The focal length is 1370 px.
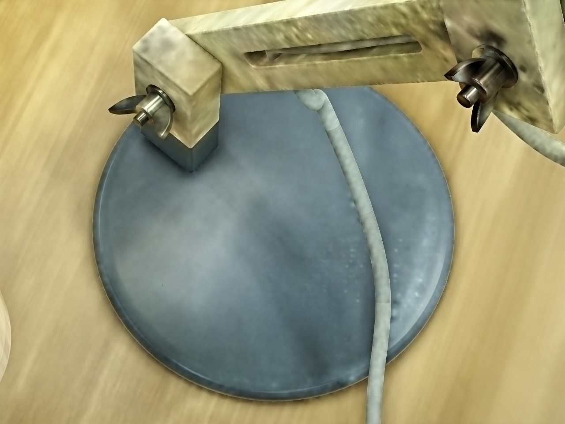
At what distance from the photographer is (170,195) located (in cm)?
56.9

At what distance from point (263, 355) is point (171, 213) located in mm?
71

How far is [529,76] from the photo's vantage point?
0.342 meters

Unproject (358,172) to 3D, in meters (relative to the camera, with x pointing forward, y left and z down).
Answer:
(0.513, -0.029, -0.015)

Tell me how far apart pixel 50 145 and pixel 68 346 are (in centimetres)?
9.0

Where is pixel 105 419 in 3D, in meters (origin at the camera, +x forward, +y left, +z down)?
(0.544, 0.070, 0.082)

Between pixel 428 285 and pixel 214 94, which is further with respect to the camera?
pixel 428 285

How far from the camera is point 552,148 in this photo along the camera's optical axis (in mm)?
393

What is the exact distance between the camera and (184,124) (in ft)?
1.725

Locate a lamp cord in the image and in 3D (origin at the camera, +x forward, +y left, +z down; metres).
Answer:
[368, 226], at (0.518, -0.033, 0.006)

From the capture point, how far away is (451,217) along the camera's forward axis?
573 mm

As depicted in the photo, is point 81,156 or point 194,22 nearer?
point 194,22

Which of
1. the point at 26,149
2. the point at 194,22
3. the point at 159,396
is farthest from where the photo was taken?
the point at 26,149

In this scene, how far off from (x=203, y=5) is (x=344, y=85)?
0.180 metres

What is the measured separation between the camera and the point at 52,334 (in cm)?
55.5

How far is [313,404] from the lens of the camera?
54.9 centimetres

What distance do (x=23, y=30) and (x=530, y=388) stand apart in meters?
0.267

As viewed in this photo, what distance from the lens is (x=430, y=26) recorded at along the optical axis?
38.3 centimetres
